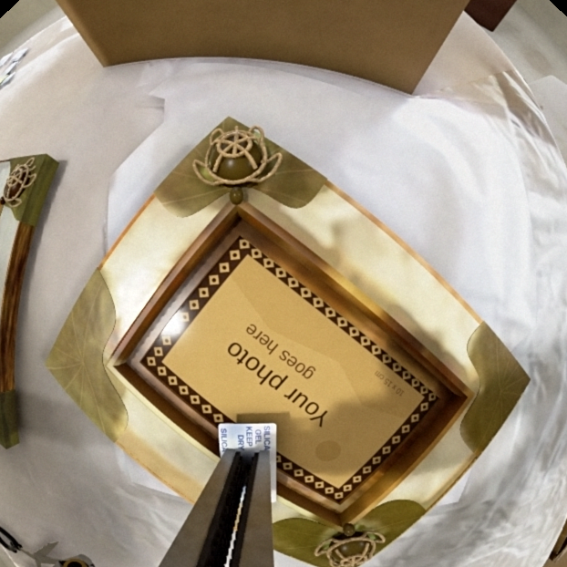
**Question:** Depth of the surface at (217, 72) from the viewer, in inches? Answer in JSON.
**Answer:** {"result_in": 6.0}

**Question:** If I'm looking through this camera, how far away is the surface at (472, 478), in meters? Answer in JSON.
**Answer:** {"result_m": 0.129}

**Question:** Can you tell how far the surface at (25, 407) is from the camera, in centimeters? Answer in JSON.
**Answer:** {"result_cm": 12.7}

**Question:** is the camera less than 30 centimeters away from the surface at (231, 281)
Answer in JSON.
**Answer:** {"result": true}

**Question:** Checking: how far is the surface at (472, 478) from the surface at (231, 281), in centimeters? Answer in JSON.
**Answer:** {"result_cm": 21.4}

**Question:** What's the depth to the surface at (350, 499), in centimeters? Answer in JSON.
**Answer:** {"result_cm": 11.3}

